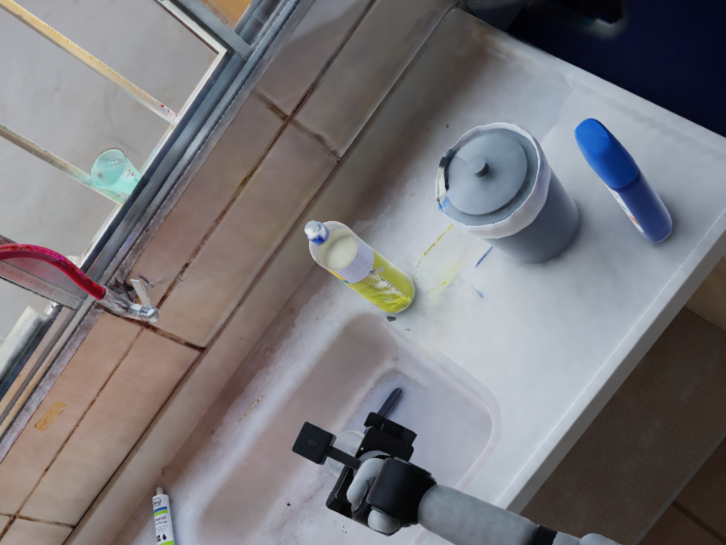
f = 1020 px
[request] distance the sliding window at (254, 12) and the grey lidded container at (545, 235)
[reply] 1.5 ft
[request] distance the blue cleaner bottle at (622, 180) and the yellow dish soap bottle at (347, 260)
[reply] 1.2 ft
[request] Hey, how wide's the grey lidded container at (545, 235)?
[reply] 0.4 ft
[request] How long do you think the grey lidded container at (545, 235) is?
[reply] 0.7 ft
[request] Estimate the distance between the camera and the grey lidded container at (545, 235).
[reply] 4.2 ft
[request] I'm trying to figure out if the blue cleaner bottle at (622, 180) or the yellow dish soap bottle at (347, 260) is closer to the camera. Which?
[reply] The blue cleaner bottle
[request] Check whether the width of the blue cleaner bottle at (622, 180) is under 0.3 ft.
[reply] Yep
